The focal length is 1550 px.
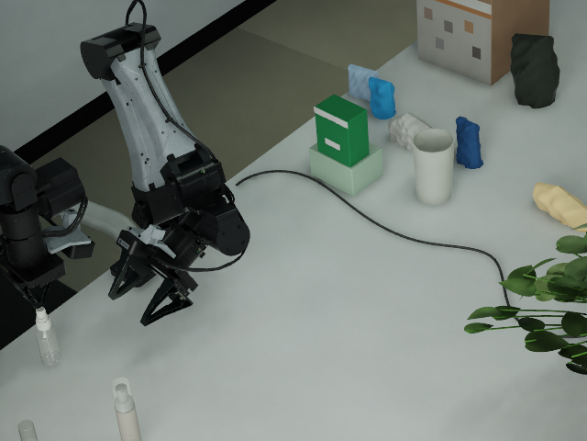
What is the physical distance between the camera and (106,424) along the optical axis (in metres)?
2.318

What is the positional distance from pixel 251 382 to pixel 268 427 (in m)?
0.100

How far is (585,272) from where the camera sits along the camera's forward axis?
2.144 m

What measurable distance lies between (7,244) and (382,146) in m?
0.832

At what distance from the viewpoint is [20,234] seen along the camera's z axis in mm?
2221

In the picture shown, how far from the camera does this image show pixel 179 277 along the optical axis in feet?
7.690

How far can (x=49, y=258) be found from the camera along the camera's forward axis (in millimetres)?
2277

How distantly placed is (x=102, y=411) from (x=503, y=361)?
613mm

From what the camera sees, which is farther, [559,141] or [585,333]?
[559,141]

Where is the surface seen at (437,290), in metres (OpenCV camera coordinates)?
(0.233, 0.113, 2.499)

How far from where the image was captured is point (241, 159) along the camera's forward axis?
13.363 feet

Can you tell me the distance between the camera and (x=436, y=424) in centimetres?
227.0

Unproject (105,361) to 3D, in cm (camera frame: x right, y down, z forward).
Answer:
(-29.5, 22.0, 242.7)

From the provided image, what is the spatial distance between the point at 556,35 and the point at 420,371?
0.983m

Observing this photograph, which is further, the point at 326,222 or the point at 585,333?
the point at 326,222

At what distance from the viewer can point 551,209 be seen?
2.607 metres

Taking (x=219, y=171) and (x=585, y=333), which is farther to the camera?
(x=219, y=171)
